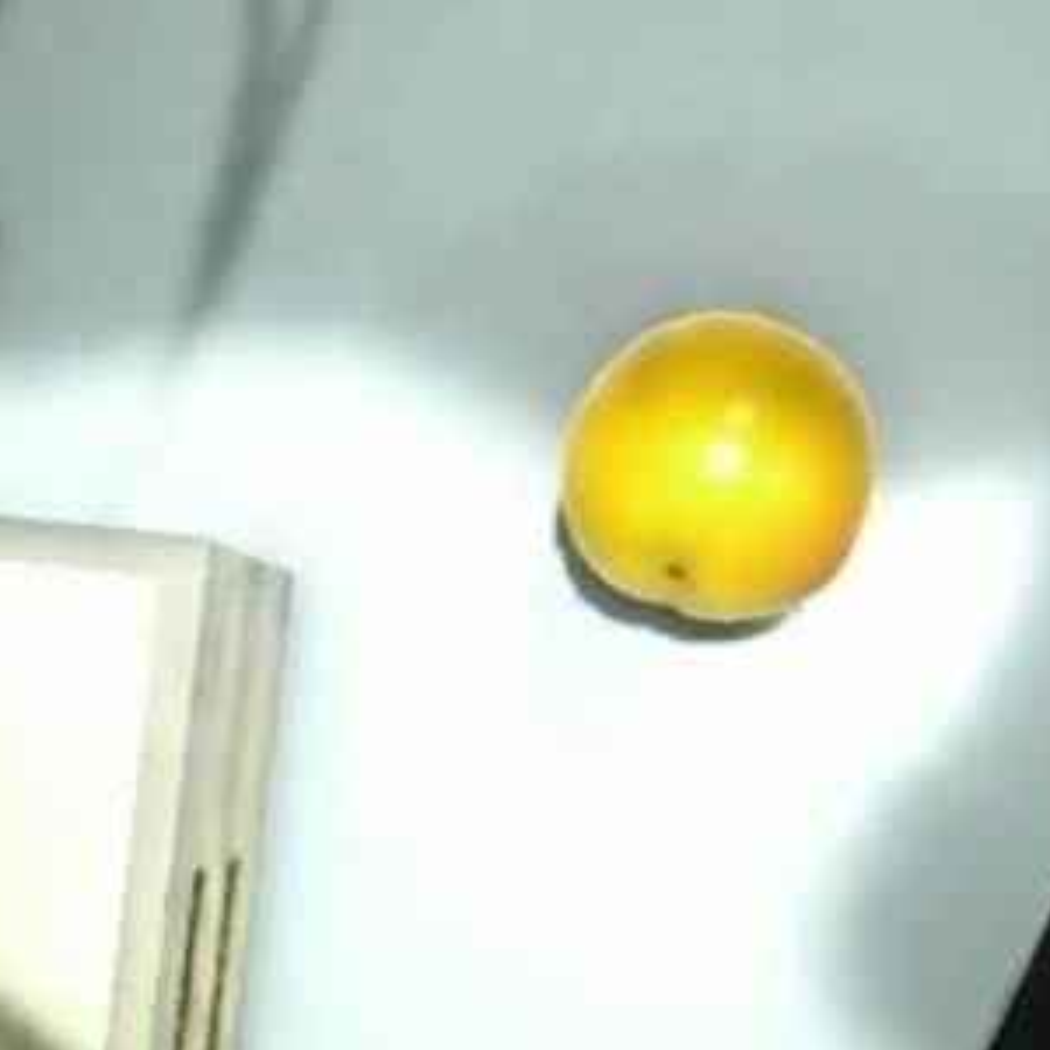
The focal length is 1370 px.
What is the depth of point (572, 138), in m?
0.30
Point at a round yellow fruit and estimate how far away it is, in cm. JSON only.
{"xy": [684, 477], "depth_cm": 24.0}
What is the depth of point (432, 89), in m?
0.30
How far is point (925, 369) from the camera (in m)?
0.29
